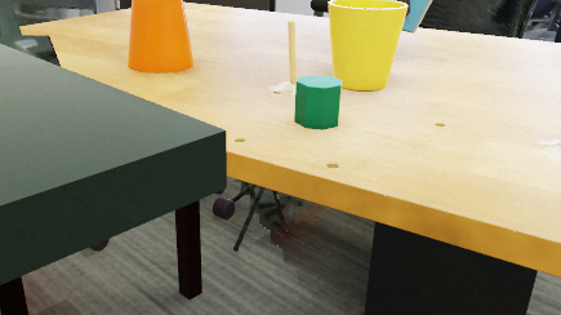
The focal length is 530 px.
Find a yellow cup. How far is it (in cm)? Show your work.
Position in the image: (359, 30)
Opposite edges: (331, 45), (398, 45)
Apparent size = 398 − 331 = 67 px
Real size ≈ 6.5 cm
Depth = focal length × real size / apparent size = 530 × 6.5 / 67 = 51.4 cm
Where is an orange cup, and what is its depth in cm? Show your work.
Position in the image: (148, 35)
Opposite edges: (130, 30), (188, 30)
Apparent size = 188 − 130 = 58 px
Real size ≈ 6.4 cm
Depth = focal length × real size / apparent size = 530 × 6.4 / 58 = 58.5 cm
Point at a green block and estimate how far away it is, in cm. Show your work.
Position in the image: (324, 109)
Opposite edges: (316, 128), (319, 76)
Apparent size = √((319 − 316)² + (128 − 76)²) = 52 px
Real size ≈ 4.5 cm
Depth = focal length × real size / apparent size = 530 × 4.5 / 52 = 45.9 cm
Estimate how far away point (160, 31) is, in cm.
58.1
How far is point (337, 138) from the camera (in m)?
0.421
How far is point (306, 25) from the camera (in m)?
0.886
